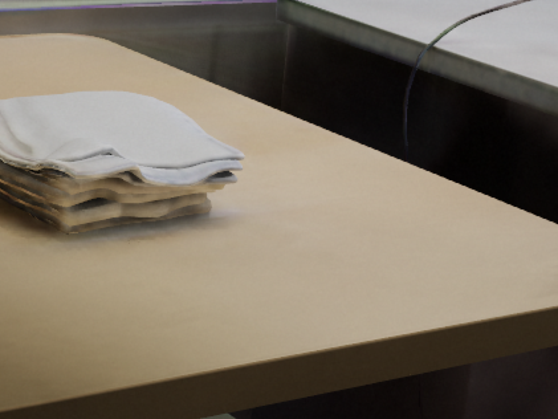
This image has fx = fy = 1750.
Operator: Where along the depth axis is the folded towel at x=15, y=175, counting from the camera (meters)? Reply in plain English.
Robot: I'd estimate 1.30 m.
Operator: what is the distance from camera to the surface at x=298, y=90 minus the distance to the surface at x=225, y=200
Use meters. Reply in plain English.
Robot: It's 0.76 m farther away.
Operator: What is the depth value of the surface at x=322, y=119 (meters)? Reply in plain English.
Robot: I'd estimate 2.13 m.
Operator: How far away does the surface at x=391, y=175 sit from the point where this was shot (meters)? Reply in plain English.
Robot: It's 1.52 m away.
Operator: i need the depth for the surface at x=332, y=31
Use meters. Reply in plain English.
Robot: It's about 2.01 m away.
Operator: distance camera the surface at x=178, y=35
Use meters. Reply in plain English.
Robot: Close to 2.09 m.
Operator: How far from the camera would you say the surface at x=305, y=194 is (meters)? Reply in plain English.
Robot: Approximately 1.44 m.
